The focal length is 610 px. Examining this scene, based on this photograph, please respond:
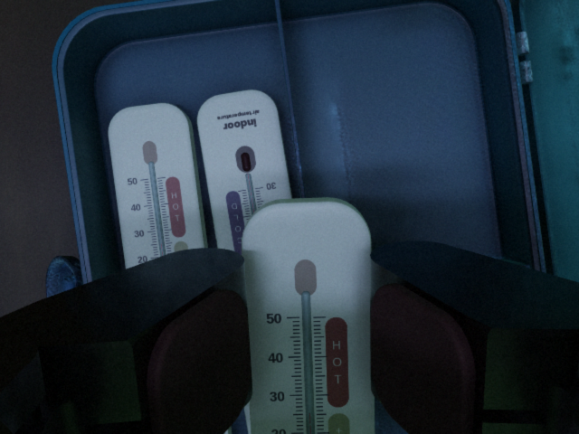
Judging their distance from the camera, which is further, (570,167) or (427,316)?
(570,167)

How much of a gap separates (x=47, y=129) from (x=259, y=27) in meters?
0.164

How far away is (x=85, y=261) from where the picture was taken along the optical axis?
0.211 m

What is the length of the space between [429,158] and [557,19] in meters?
0.076

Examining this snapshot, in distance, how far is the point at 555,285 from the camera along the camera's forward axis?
11.4 centimetres

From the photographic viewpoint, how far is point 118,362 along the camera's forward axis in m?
0.101

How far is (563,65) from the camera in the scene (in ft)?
0.781

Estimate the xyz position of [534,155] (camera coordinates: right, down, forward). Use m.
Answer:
(0.087, -0.022, 0.215)

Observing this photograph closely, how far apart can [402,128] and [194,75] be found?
0.083 m

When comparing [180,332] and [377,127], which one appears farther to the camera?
[377,127]

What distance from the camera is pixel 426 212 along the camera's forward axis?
23.6 cm

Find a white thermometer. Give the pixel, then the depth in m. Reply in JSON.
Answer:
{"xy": [168, 185], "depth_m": 0.228}

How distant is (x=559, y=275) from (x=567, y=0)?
109 mm

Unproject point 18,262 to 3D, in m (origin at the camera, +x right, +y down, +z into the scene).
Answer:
(-0.152, 0.026, 0.343)

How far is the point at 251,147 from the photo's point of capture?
0.747 ft

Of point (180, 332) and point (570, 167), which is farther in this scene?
point (570, 167)

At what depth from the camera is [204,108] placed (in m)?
0.228

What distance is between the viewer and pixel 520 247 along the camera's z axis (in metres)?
0.218
